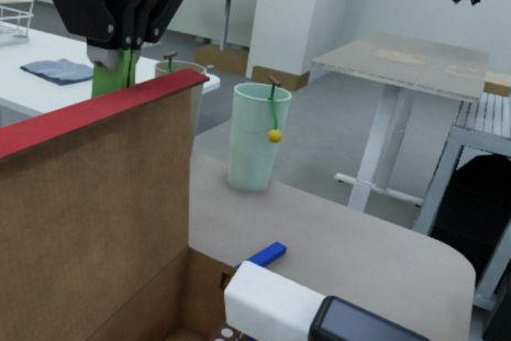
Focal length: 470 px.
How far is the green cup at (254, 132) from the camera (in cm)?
74.6
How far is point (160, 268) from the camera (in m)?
0.395
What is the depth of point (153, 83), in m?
0.312
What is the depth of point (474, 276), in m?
0.617
